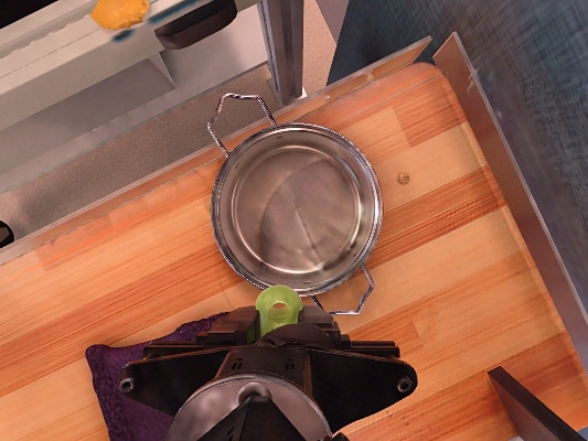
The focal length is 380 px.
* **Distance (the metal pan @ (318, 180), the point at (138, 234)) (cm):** 12.1
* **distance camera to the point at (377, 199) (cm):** 21.5
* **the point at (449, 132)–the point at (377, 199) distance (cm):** 7.3
